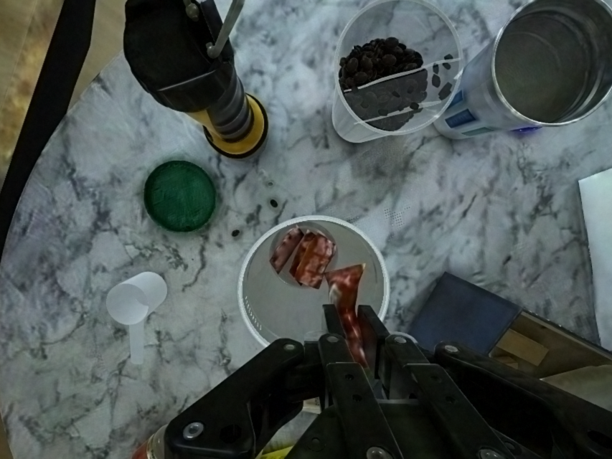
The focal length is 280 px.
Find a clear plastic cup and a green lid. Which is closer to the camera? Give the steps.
Clear plastic cup: pixel (412, 92), depth ≈ 21.0 cm
Green lid: pixel (192, 201), depth ≈ 33.6 cm
Depths: 21.0 < 33.6
Closer to the camera: clear plastic cup
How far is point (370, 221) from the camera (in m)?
0.344
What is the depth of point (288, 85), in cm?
32.5
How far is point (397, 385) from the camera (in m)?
0.104
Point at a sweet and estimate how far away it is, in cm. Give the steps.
Position in the image: (293, 242)
Opposite edges: (273, 267), (299, 227)
Apparent span = √((299 - 273)² + (267 - 227)²) = 48 px
Physical span ≈ 5.6 cm
Distance = focal length · physical span / apparent span = 280 · 5.6 / 48 = 32.7 cm
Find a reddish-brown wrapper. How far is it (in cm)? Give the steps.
Position in the image: (316, 255)
Opposite edges: (305, 284), (326, 238)
Apparent span = √((326 - 305)² + (284 - 238)²) = 51 px
Physical span ≈ 6.1 cm
Distance = focal length · physical span / apparent span = 280 · 6.1 / 51 = 33.5 cm
